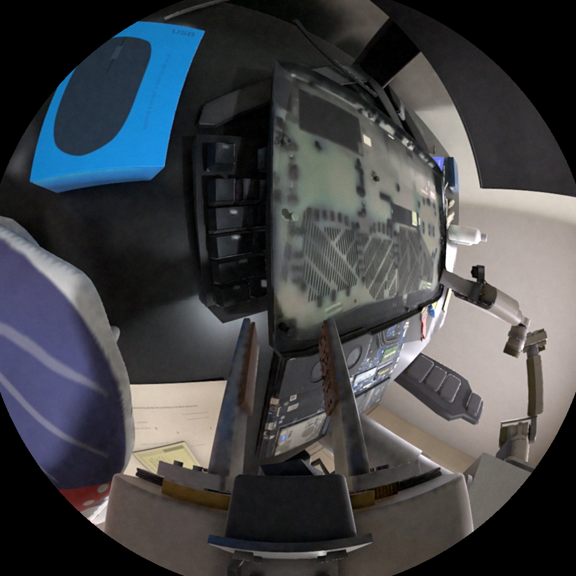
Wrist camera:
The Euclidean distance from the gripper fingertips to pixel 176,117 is 19 centimeters.
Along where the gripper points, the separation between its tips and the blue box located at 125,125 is 3 centimeters.
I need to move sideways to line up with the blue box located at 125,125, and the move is 9 centimeters to the left.
